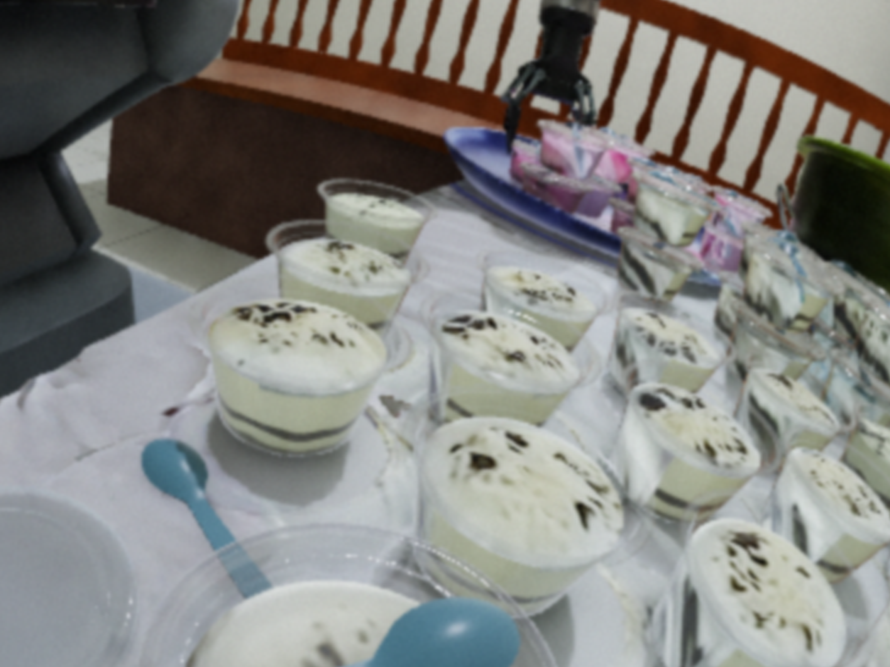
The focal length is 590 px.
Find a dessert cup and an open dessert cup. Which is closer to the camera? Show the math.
Dessert cup: pixel (666, 204), depth ~ 41.5 cm
Open dessert cup: pixel (265, 340), depth ~ 19.3 cm
Comparison: 19.3 < 41.5
Answer: open dessert cup
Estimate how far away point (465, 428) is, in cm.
18.6
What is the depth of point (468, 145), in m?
0.754
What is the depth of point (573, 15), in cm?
58.9
